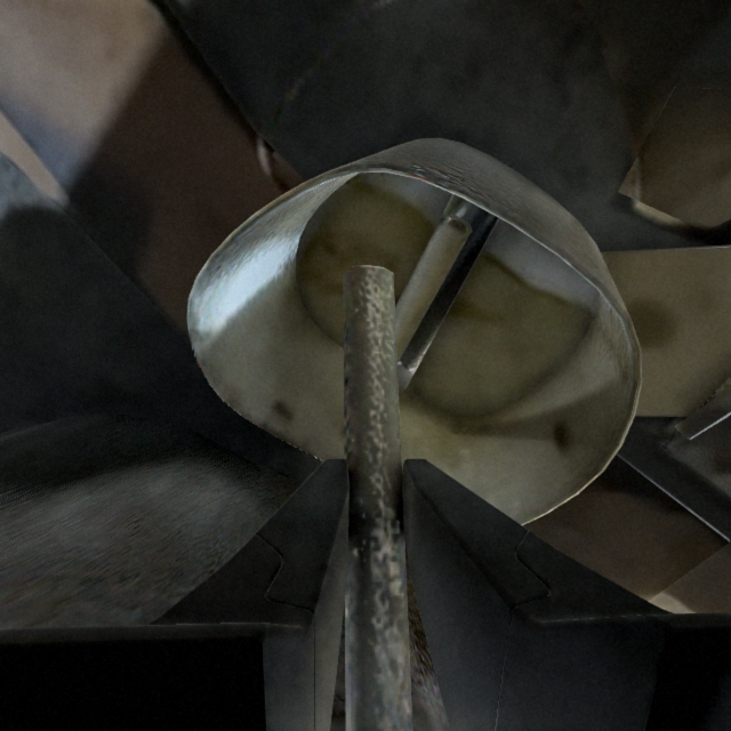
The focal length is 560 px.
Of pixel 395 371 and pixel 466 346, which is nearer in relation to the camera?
pixel 395 371

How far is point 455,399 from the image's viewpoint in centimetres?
23.7

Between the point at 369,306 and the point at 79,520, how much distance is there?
15.8 centimetres

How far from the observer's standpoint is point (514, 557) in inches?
2.71

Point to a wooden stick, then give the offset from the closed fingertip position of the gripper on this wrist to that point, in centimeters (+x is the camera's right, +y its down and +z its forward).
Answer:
(383, 667), offset (0.2, 2.9, -1.4)

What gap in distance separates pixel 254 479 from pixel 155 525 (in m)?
0.071

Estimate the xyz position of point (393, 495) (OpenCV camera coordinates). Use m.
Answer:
(0.005, 0.025, 0.108)

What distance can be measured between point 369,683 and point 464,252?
14.0 cm

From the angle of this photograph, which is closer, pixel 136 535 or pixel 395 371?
pixel 395 371

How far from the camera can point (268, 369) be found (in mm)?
206

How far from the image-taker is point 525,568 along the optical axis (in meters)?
0.067

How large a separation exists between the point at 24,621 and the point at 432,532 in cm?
12.9

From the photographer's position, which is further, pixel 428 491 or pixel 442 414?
pixel 442 414

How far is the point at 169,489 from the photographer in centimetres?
24.7

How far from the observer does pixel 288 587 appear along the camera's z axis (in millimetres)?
62

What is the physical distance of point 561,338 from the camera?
213 mm

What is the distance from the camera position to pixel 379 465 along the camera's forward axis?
109 millimetres

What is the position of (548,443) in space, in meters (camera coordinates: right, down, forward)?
(0.061, 0.026, 0.189)
